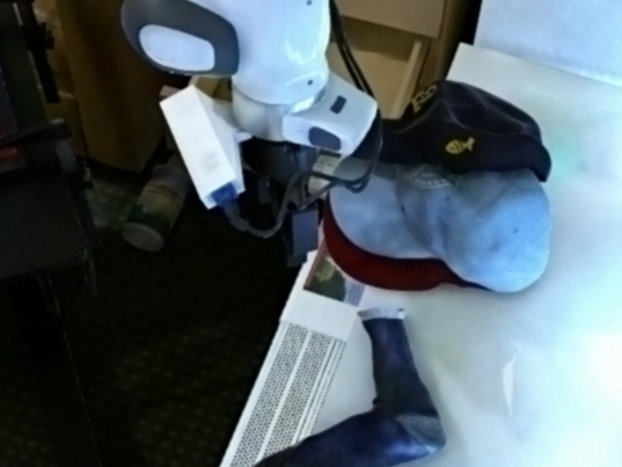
1. Which one's nearer, the light blue cap seen at (507, 212) or the bottle seen at (169, 181)?
Closer: the light blue cap
2. Determine whether the dark navy cap seen at (468, 124) is positioned at a distance of less than 2 feet from the camera.
Nope.
3. Please compute the straight-line distance between the bottle seen at (169, 181) and the light blue cap seen at (507, 212). In feet, please.
I'd say 3.7 feet.
4. depth of pixel (348, 272)
In feet, please.
About 4.3 feet.
5. Estimate depth: pixel (583, 117). In feet, please.
4.7 feet.
6. Can you tell how far pixel (286, 202) is from the camera, in feet?
I'd say 3.4 feet.
7. In this picture, how far from the camera is pixel (386, 192), in feet?
Close to 4.3 feet.
